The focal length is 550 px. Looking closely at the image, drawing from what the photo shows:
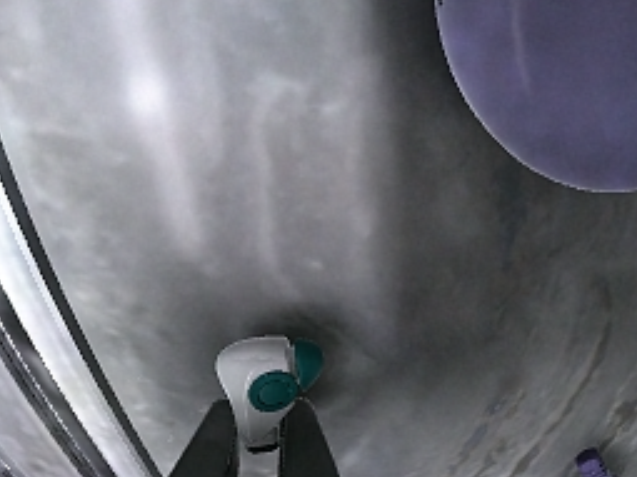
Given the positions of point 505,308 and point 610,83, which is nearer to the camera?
point 610,83

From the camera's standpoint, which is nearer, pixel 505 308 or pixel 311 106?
pixel 311 106

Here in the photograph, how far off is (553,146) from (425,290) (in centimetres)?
4.1

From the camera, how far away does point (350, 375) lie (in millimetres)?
101

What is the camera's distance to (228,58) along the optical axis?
6.8 centimetres

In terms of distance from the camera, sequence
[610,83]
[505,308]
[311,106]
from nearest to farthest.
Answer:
[610,83] → [311,106] → [505,308]

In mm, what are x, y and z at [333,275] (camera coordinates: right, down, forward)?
(2, 6, 88)

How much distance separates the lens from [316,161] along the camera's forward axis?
0.252ft

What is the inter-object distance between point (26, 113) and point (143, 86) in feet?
0.064

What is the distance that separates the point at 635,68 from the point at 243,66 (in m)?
0.048

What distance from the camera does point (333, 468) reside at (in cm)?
7.4

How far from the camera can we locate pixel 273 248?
0.278 feet

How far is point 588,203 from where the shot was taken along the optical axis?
3.26 inches

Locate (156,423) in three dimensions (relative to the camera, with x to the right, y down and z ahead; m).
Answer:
(-0.033, 0.040, 0.109)

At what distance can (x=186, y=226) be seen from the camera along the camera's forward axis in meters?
0.082

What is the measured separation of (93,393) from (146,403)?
1.1cm

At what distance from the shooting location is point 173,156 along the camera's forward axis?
0.248 ft

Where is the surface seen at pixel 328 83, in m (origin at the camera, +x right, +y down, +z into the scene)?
(0.001, -0.020, 0.071)

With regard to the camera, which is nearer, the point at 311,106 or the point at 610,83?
the point at 610,83

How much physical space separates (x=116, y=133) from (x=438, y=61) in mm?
46

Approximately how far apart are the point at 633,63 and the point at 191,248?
6.6 cm

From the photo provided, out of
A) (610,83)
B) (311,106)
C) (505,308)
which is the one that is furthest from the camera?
(505,308)

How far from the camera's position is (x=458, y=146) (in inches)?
3.00
